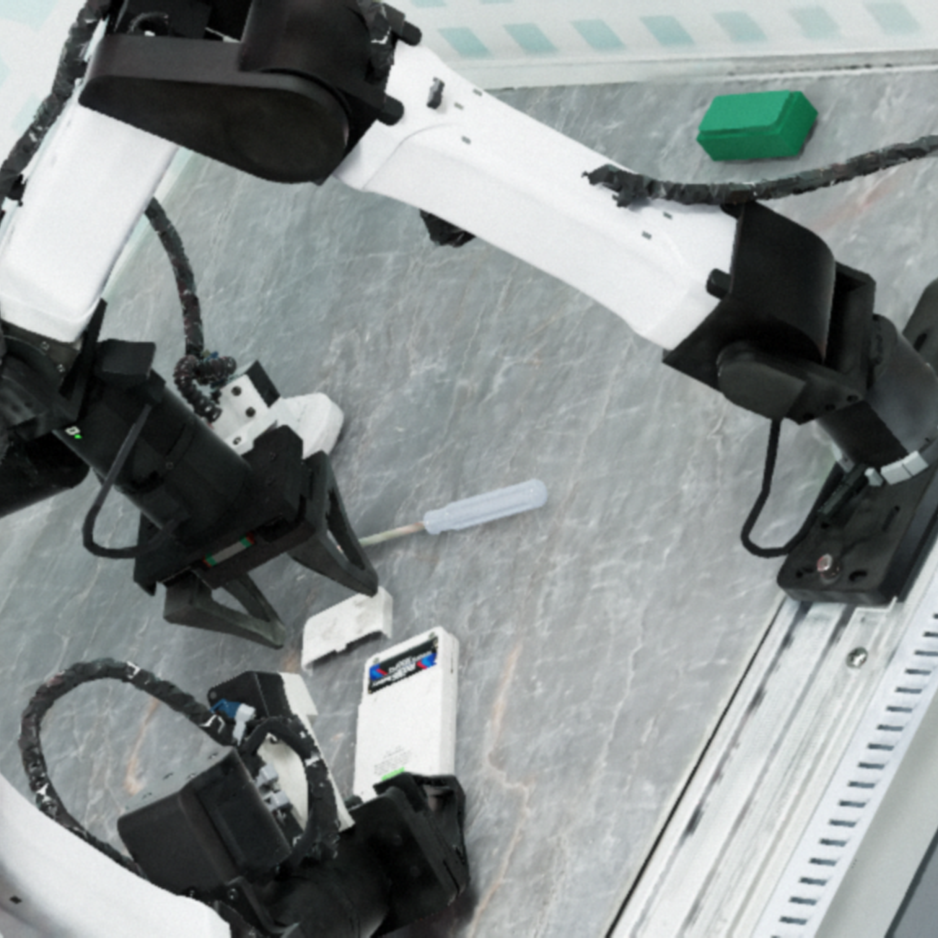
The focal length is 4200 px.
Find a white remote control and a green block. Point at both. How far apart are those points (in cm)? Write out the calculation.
White remote control: at (403, 731), depth ≈ 220.7 cm
Green block: at (767, 124), depth ≈ 235.6 cm
Difference in the image plane ≈ 38.4 cm
Depth difference = 235.6 - 220.7 = 14.9 cm
Straight-line distance = sqrt(difference in the image plane^2 + depth difference^2) = sqrt(38.4^2 + 14.9^2) = 41.2 cm
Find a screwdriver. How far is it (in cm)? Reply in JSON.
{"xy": [521, 497], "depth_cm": 228.6}
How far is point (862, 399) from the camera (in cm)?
205.7
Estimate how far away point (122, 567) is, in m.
2.49
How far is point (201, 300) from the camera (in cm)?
262.9
